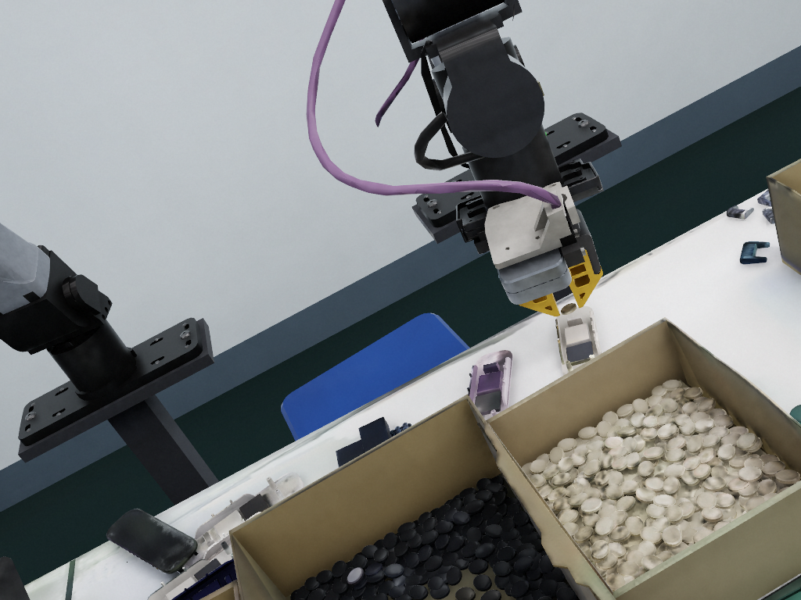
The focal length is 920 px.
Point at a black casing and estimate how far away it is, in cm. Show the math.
Pixel: (135, 523)
Endpoints: (142, 560), (164, 522)
Size in the image = sqrt((164 - 142)^2 + (560 - 522)^2) = 44 px
Actual size ≈ 3.2 cm
Depth = focal length * actual size / size in the image = 920 * 3.2 / 44 = 66.9 cm
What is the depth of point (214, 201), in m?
2.224
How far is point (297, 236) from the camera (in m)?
2.318
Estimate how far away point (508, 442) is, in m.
0.588
